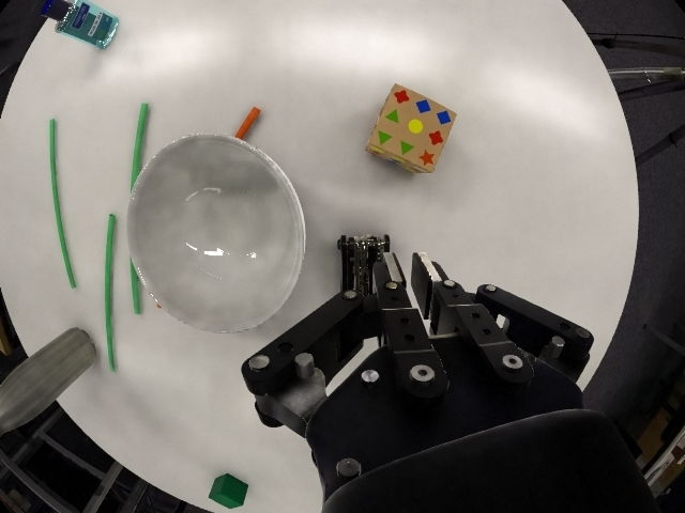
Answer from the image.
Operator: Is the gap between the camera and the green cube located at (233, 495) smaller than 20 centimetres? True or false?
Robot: False
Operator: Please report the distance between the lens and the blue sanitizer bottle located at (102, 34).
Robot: 18.6 centimetres
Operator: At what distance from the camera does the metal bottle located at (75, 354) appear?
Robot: 27.3 centimetres
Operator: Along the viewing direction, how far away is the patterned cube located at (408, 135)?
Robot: 19.8 centimetres
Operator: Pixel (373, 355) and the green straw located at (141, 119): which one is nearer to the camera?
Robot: Pixel (373, 355)
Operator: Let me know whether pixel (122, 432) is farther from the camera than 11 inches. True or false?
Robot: True
